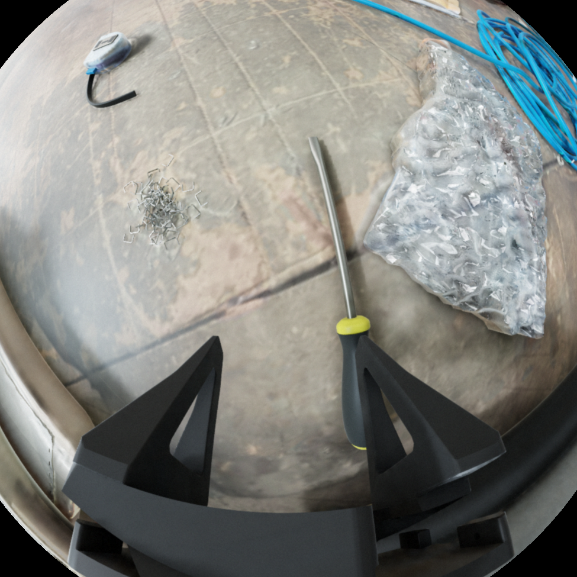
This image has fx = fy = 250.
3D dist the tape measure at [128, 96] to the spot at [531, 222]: 0.442 m
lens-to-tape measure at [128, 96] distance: 0.171 m
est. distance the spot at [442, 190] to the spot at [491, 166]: 0.069 m
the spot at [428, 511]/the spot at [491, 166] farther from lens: the spot at [491, 166]
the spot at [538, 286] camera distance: 0.145 m
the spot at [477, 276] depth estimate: 0.159 m
